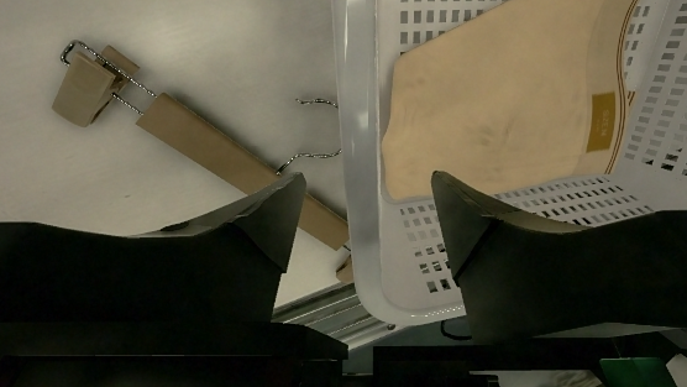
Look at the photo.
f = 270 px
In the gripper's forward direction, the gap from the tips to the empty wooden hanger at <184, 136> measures 4 centimetres.
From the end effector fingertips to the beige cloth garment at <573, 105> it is 23 centimetres.
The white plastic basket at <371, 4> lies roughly 8 centimetres from the fingertips.
